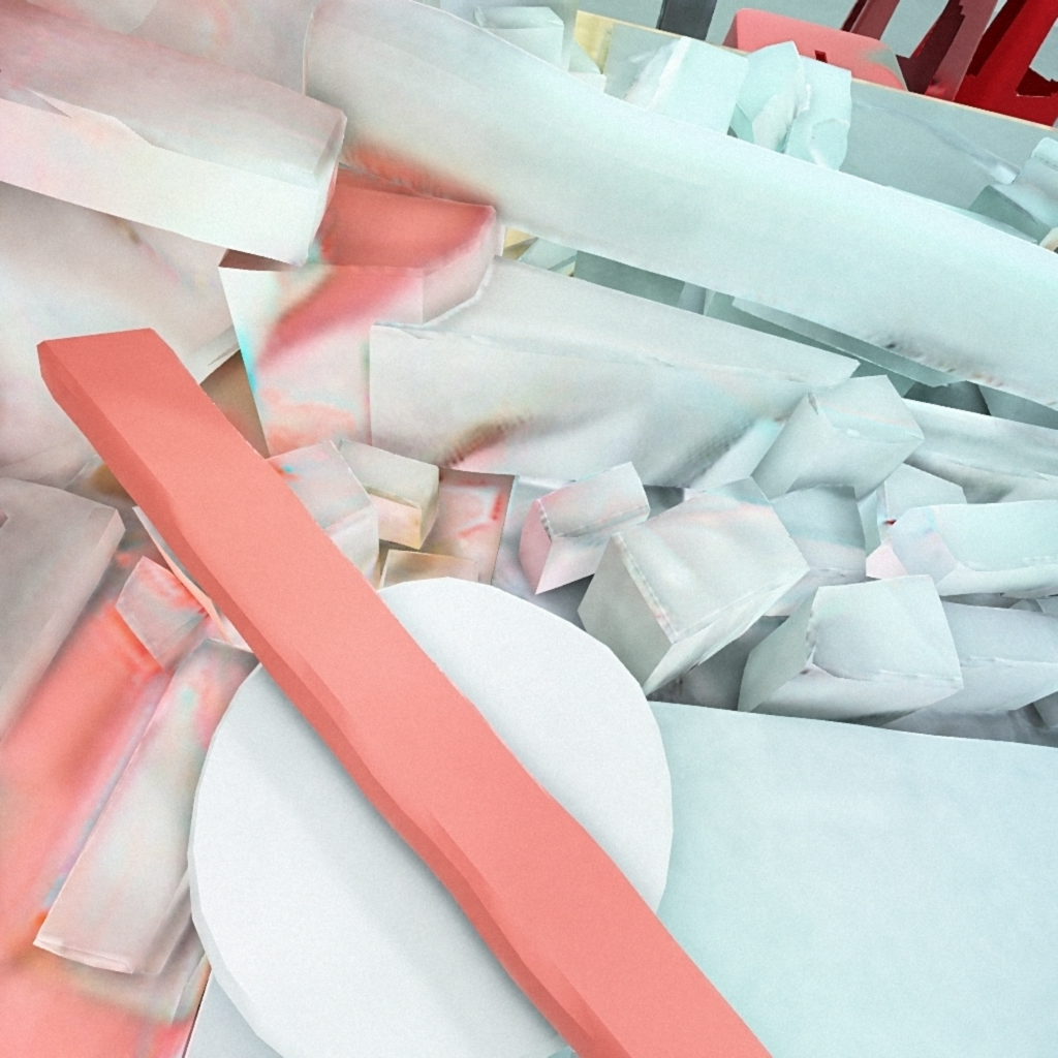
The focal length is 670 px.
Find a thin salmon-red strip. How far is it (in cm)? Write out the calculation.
Location: (536, 854)
Endpoints: (336, 756), (442, 670)
Size in the image = √((442 − 336)² + (756 − 670)²) = 136 px
Actual size ≈ 1.9 cm
Depth = focal length × actual size / size in the image = 670 × 1.9 / 136 = 9.4 cm
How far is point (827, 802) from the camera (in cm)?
13.1
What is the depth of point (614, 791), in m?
0.106
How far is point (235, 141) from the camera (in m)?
0.114
